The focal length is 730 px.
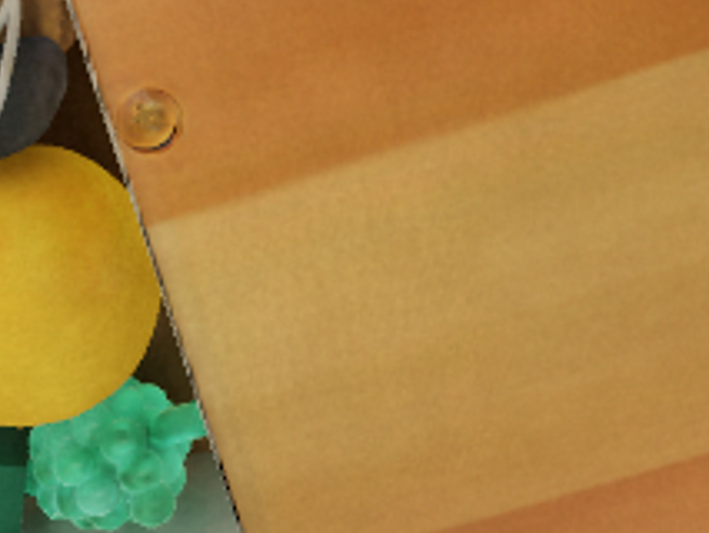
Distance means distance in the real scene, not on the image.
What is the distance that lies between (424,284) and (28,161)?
84mm

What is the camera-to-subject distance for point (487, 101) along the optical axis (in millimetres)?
111

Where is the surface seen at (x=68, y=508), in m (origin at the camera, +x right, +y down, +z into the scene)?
(-0.076, 0.063, 0.175)

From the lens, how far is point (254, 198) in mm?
104

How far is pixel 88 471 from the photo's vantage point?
0.173 metres

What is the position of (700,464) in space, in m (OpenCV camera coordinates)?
(0.051, 0.032, 0.133)

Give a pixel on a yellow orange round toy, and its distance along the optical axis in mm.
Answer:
(8, 324), 128 mm

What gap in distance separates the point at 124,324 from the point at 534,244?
0.256 ft

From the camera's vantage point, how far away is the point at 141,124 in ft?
0.321

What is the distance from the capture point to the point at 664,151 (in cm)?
12.0

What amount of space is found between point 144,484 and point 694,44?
138 millimetres

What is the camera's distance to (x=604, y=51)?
0.115m

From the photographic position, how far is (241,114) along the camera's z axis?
0.334 feet

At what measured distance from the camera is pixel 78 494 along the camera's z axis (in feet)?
0.569
